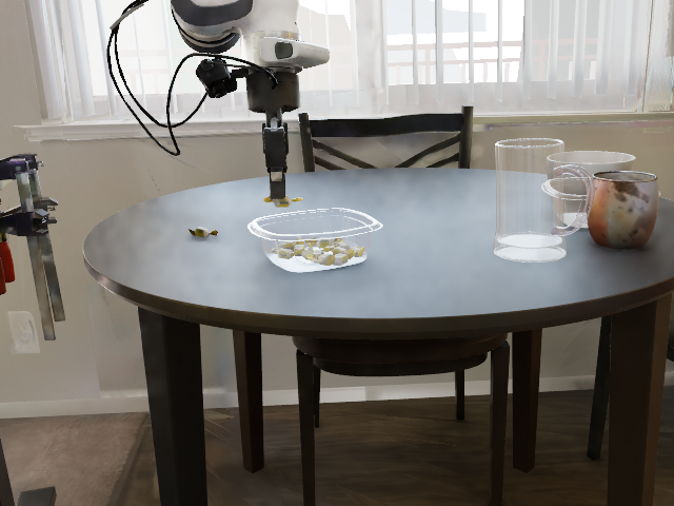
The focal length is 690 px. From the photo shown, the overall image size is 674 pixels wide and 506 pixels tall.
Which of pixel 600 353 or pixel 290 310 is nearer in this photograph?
pixel 290 310

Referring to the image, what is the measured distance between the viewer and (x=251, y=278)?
2.997 feet

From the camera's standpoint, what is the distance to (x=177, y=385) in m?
0.98

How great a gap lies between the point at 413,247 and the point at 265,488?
0.94 meters

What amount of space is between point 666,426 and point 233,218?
1.39m

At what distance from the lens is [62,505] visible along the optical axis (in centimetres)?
166.8

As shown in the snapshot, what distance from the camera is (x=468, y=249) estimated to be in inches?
40.02

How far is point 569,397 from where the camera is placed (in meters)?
2.10

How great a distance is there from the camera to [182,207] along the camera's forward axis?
54.39 inches

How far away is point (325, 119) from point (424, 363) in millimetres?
711

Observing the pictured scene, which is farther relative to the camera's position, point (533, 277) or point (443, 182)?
point (443, 182)

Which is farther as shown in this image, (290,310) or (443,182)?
(443,182)

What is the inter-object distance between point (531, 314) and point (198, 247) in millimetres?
534

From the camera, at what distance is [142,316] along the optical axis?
977 mm

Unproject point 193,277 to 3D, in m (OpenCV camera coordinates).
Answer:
(-0.192, 0.033, 0.926)

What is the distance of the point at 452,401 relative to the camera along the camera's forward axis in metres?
2.10

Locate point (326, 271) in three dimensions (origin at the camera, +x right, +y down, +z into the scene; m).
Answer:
(-0.013, 0.025, 0.934)

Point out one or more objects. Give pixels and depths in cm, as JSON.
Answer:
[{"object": "copper mug", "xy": [621, 197], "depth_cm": 95.7}, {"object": "clear lunchbox", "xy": [331, 250], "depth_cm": 92.2}, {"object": "clear glass mug", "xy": [529, 187], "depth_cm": 91.7}, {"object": "black chair", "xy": [325, 355], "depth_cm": 147.3}]
